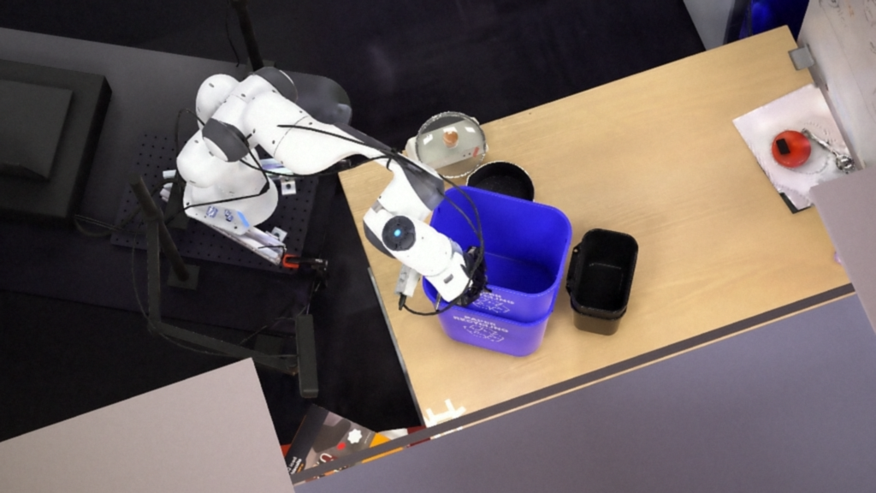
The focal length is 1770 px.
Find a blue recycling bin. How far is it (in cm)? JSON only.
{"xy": [464, 322], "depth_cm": 390.8}
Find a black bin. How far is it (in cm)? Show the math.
Position in the image: (611, 262)
Opposite edges: (592, 314), (609, 230)
Span in pixels = √((609 − 592)² + (314 − 230)²) = 86 px
Physical span ≈ 20.0 cm
Distance from the camera = focal length × physical span / span in pixels = 1770 × 20.0 / 86 = 411.6 cm
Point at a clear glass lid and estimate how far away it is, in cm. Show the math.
Position in the image: (461, 144)
Opposite edges: (422, 125), (481, 162)
Span in pixels = √((481 − 422)² + (162 − 125)²) = 70 px
Physical span ≈ 16.9 cm
Distance from the camera = focal length × physical span / span in pixels = 1770 × 16.9 / 70 = 427.3 cm
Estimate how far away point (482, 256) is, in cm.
342.2
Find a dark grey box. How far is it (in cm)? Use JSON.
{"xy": [62, 188], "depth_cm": 420.5}
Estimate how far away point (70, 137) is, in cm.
425.2
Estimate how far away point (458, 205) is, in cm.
372.5
